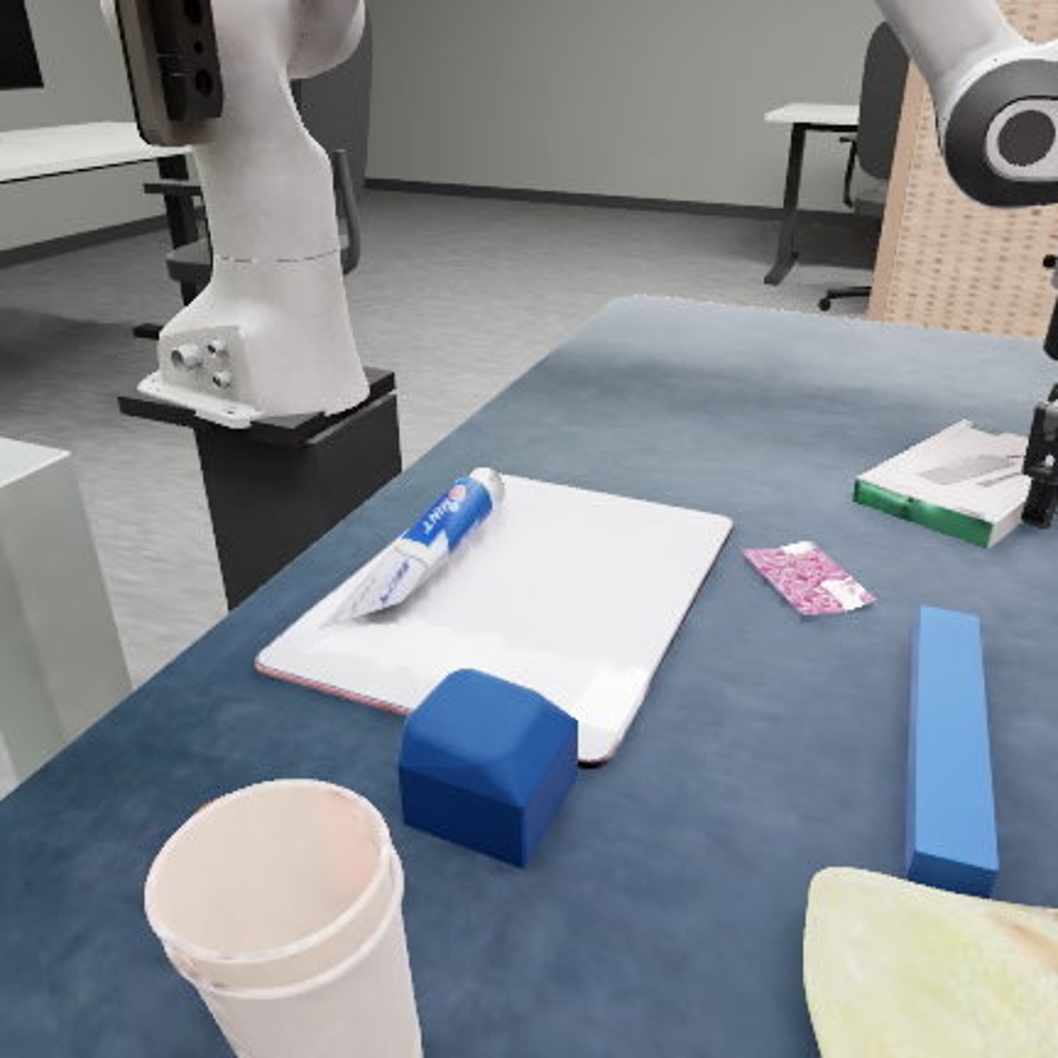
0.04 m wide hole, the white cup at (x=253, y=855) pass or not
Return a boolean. False
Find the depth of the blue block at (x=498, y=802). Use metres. It's about 0.400 m away.
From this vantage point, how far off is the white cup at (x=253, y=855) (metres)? 0.319 m or so.
